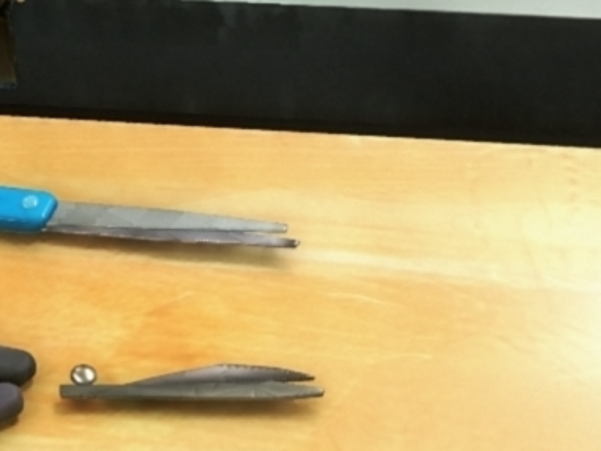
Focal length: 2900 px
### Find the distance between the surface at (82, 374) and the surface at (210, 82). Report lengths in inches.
16.6

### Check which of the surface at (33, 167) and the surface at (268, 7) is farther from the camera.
surface at (268, 7)

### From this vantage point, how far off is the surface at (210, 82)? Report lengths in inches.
54.7

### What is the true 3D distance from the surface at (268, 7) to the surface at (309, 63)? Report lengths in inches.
1.5

